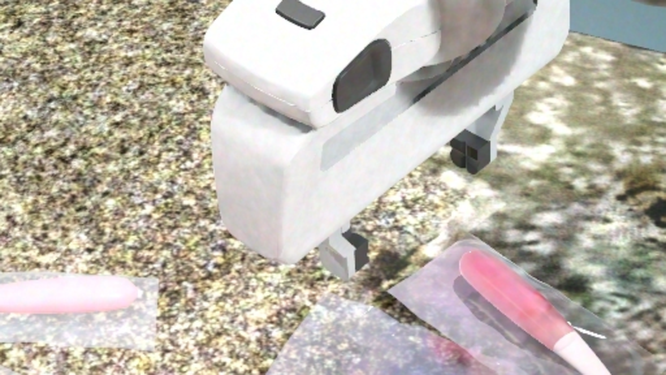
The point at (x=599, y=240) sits 72.8 cm from the camera.
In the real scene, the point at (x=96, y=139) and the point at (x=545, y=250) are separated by 24.7 cm, point to point.
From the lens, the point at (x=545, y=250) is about 72.5 cm away.
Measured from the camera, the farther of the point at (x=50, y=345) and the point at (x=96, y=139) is the point at (x=96, y=139).
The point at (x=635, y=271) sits 71.1 cm from the camera.
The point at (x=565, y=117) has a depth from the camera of 79.5 cm.
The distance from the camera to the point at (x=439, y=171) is 77.1 cm.
